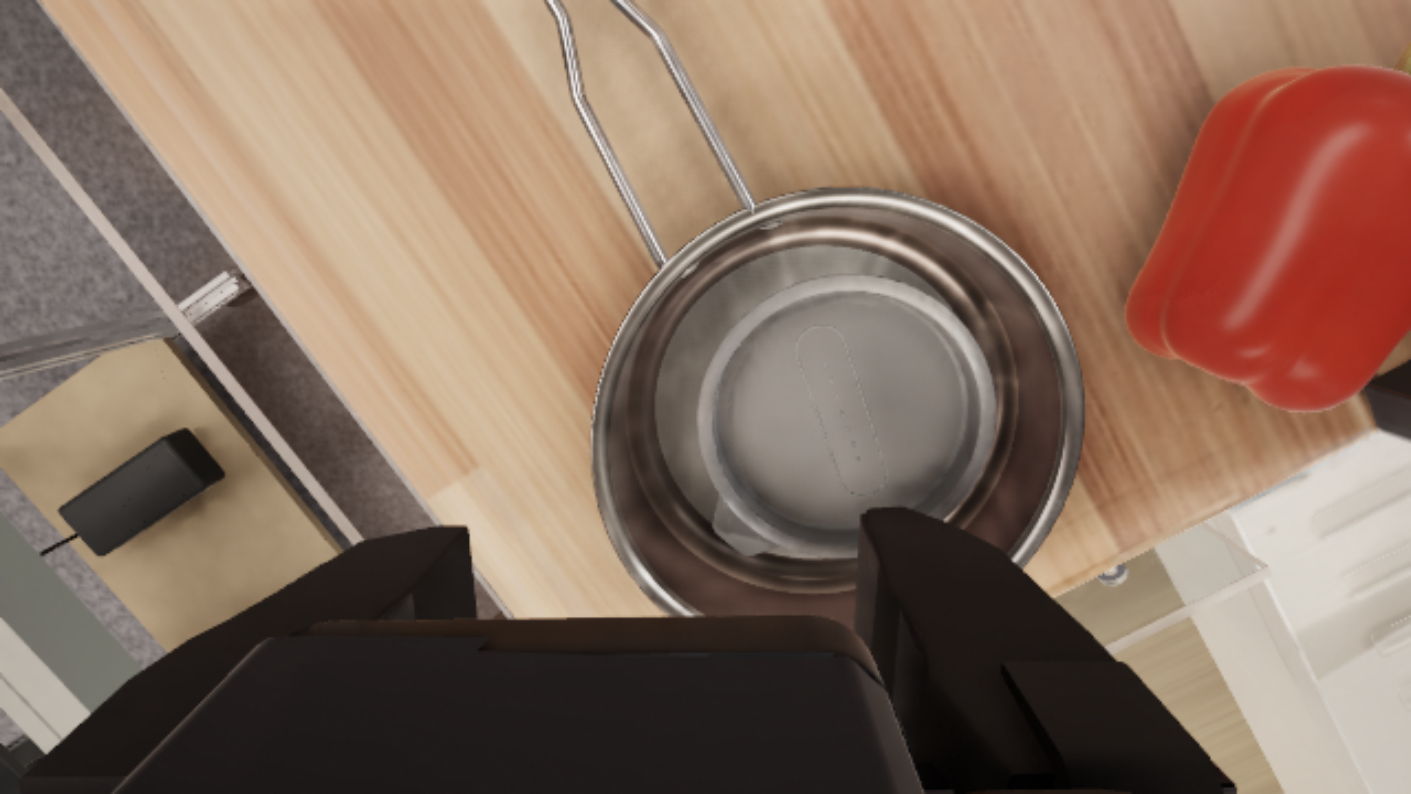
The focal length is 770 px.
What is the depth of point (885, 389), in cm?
17.7
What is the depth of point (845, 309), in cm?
17.3
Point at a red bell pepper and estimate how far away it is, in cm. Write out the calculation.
Pixel: (1255, 263)
Endpoints: (1267, 73), (1267, 403)
Size in the image = 403 - 73 = 330 px
Actual size ~ 6.2 cm
Depth = focal length * actual size / size in the image = 770 * 6.2 / 330 = 14.5 cm
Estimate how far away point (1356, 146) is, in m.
0.125
